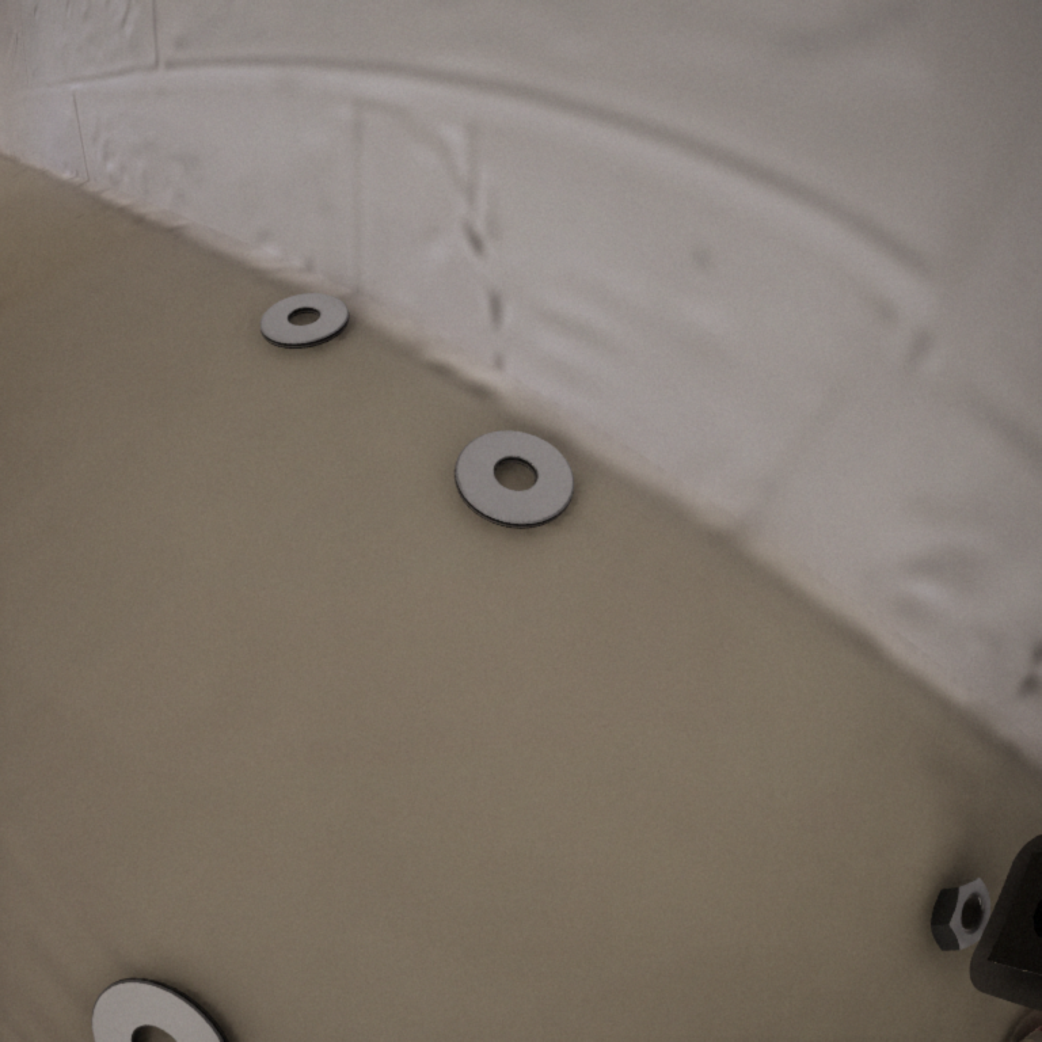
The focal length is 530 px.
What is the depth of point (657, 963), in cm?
5.0
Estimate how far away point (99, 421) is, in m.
0.081
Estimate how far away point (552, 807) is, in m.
0.061
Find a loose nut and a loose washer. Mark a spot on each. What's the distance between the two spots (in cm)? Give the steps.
Loose nut: at (954, 904), depth ≈ 5.0 cm
Loose washer: at (479, 456), depth ≈ 8.9 cm
Difference in the image plane ≈ 10.8 cm
Depth difference = 8.9 - 5.0 = 3.9 cm
Total distance = sqrt(difference in the image plane^2 + depth difference^2) = sqrt(10.8^2 + 3.9^2) = 11.5 cm
